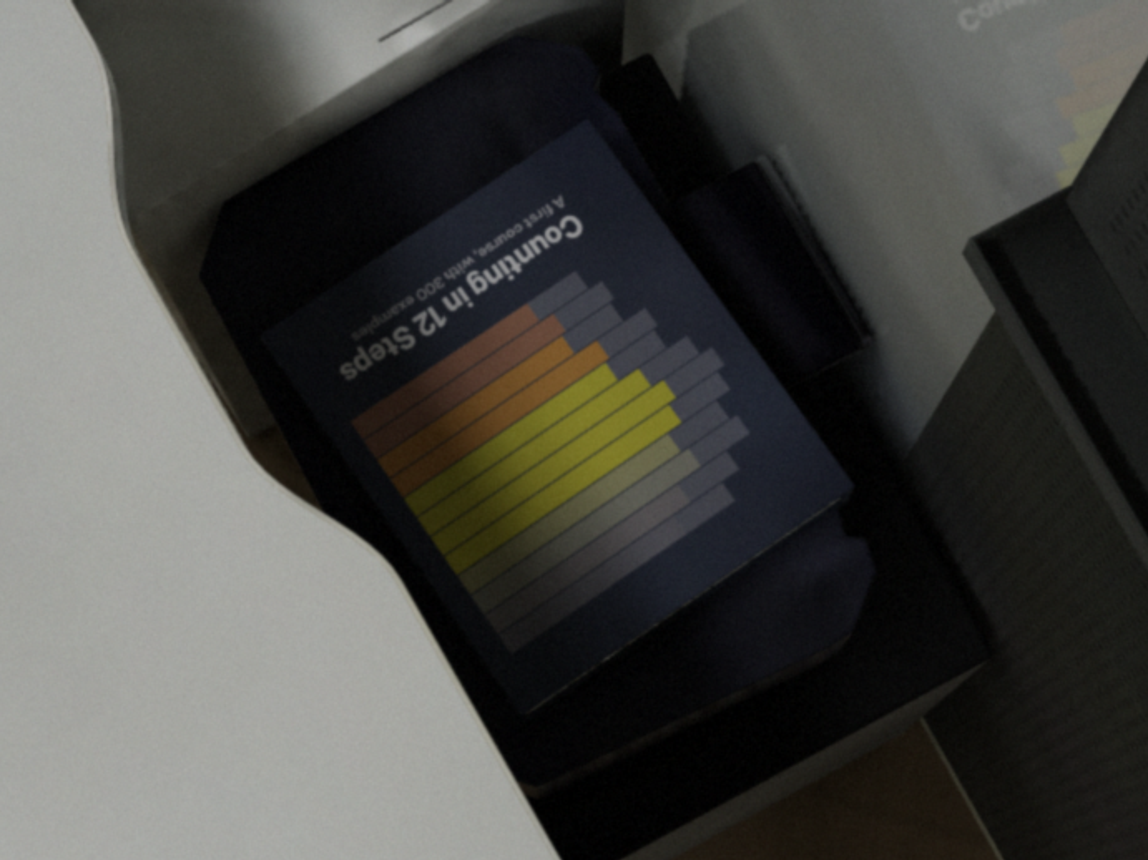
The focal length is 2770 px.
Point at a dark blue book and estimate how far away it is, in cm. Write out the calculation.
Position in the image: (537, 420)
Edges: (427, 225), (691, 607)
Apparent size = sqrt((691 - 427)**2 + (607 - 225)**2) = 464 px
Physical size ~ 23.8 cm
Depth = focal length * physical size / apparent size = 2770 * 23.8 / 464 = 142.1 cm
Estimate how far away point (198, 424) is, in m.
1.188
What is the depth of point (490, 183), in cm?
141.9
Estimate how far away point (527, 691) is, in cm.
136.9
